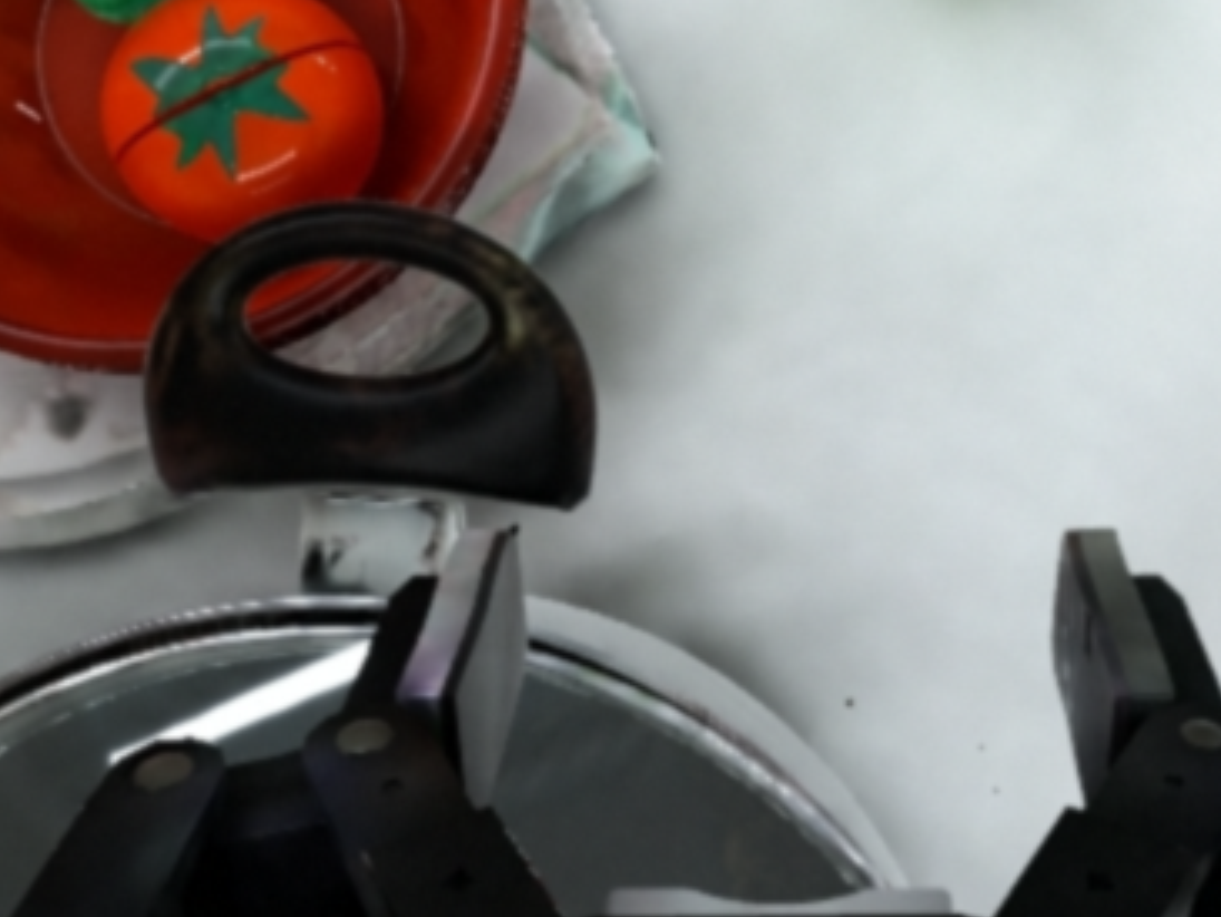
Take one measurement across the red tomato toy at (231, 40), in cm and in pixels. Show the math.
Real span ≈ 5.1 cm
Edges: (100, 103), (316, 0)
Span in the image = √((316 − 100)² + (103 − 0)²) = 239 px
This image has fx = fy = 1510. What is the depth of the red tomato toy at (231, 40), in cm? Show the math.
Distance = focal length × real span / span in the image = 1510 × 5.1 / 239 = 32.2 cm
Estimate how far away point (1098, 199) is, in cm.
38.1
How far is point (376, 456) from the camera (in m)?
0.27
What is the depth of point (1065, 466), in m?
0.38
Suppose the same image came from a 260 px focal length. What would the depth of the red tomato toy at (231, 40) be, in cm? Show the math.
Distance = focal length × real span / span in the image = 260 × 5.1 / 239 = 5.5 cm
